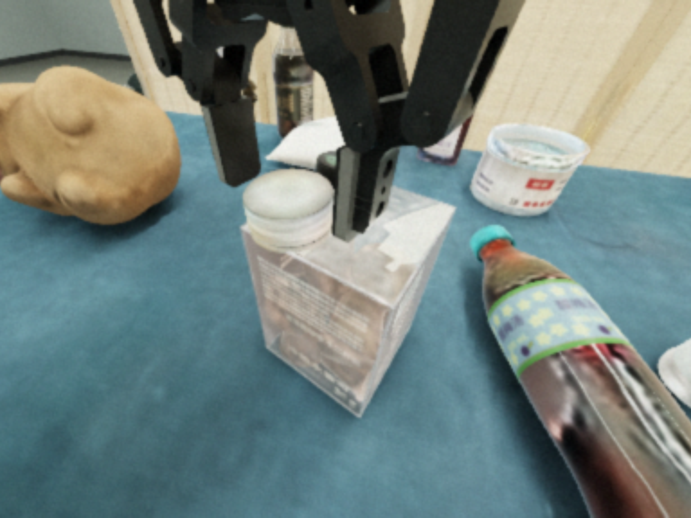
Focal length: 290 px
The brown plush toy seen at (x=9, y=141) vs point (x=272, y=479), which is nearer the lens? Tell me briefly. Answer: Point (x=272, y=479) is closer.
Give me the range from the camera to the cola bottle seen at (x=560, y=376). Tell me briefly. Answer: Looks like 167 mm.
the depth at the clear box seen at (x=371, y=299)? Tell me briefly. Answer: Maybe 113 mm.
Depth of point (x=335, y=414) from the viewer? Tell me briefly. Answer: Roughly 185 mm.
how much further is point (x=231, y=241) than point (x=461, y=71) from the cam
Tell me briefly. Answer: Point (x=231, y=241) sits 232 mm further back.
The brown plush toy seen at (x=9, y=141) and point (x=335, y=414): distance? Tell me briefly. Answer: Close to 364 mm.
Find the real distance, not the image one, between the cola bottle seen at (x=560, y=376) and point (x=179, y=232). Tell me briefly. Answer: The distance is about 335 mm.
is point (x=179, y=232) further away than 480 mm from cam
Write 1 for yes and 0 for no. Answer: 0
